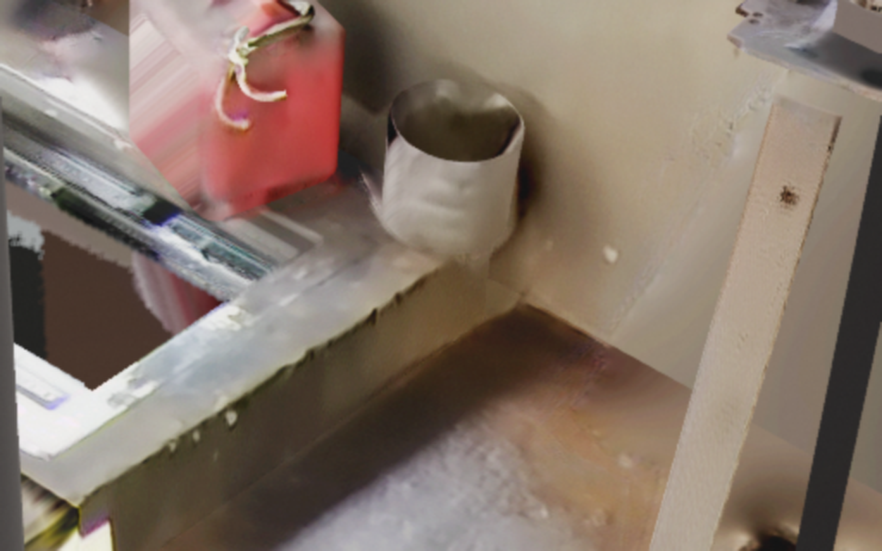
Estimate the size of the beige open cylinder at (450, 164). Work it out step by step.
True size ≈ 21.2 cm
Edge pixels: (441, 252), (460, 81)
Apparent size = √((460 − 441)² + (252 − 81)²) = 172 px
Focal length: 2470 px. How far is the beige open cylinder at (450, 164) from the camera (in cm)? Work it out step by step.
Depth = focal length × true size ÷ apparent size = 2470 × 21.2 ÷ 172 = 304.4 cm
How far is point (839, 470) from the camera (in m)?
2.570
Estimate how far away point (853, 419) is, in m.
2.527
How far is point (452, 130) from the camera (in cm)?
297.3
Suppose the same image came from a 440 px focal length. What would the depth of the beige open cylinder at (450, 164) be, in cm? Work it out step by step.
Depth = focal length × true size ÷ apparent size = 440 × 21.2 ÷ 172 = 54.2 cm
